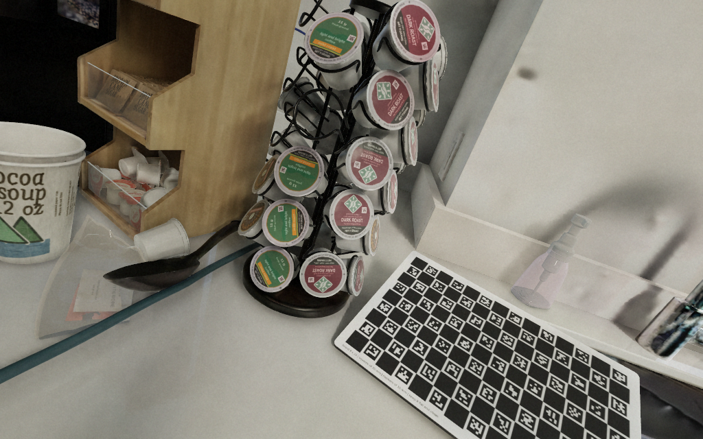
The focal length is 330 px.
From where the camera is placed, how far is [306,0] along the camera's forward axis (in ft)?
3.082

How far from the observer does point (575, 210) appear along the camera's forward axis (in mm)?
622

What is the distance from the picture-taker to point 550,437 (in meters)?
0.314

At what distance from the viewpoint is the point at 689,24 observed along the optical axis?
1.643ft

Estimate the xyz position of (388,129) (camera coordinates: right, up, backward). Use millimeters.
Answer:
(33, 80, -290)

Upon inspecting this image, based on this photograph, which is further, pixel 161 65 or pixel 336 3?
pixel 336 3

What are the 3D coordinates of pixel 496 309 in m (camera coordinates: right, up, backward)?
(0.190, -0.117, -0.427)

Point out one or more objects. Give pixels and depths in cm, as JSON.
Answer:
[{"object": "black serving spoon", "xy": [150, 281], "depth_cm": 31.6}]

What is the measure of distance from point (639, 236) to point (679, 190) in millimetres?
100

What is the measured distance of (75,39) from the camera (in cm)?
45.1

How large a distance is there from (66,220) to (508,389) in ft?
1.629

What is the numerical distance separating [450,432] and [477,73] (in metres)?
0.787

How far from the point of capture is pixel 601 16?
0.513 m

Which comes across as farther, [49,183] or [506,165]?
[506,165]

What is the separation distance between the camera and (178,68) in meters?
0.497

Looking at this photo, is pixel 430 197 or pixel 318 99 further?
pixel 430 197

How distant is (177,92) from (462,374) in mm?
433

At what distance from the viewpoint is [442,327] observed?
0.394 meters
